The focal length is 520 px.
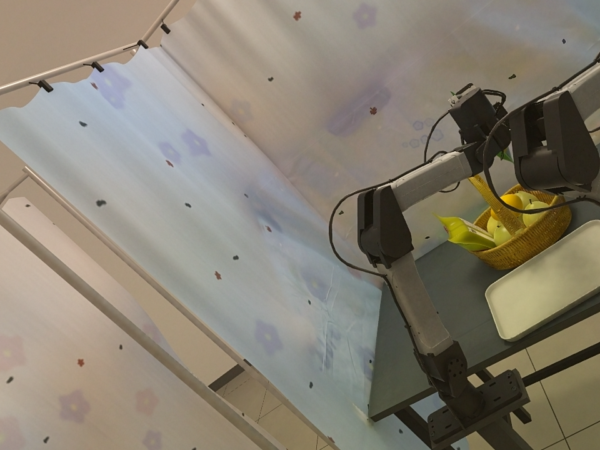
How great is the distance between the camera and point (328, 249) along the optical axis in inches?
63.37

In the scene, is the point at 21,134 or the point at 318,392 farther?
the point at 318,392

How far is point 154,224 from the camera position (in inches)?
43.13

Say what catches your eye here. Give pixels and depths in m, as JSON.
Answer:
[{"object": "white tray", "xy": [577, 275], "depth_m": 1.092}, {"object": "yellow snack bag", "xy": [482, 240], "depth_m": 1.284}]

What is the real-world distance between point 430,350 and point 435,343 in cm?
1.6

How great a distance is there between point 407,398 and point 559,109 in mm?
768

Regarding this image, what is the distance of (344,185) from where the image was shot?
5.272 feet

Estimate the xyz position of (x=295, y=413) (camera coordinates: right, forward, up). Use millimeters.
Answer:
(-18, 2002, -726)

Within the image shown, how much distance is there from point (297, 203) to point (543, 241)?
26.99 inches

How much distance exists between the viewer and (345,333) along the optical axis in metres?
1.401

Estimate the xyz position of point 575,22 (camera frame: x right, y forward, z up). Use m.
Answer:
(0.688, 1.299, 0.505)

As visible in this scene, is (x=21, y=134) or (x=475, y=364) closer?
(x=21, y=134)

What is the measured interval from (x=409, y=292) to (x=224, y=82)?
895mm

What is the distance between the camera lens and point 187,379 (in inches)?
40.54

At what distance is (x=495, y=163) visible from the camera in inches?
59.08

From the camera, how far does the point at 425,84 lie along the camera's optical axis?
1.434 m

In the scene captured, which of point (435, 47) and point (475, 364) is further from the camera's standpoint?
point (435, 47)

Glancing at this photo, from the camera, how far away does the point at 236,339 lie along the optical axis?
1.081 metres
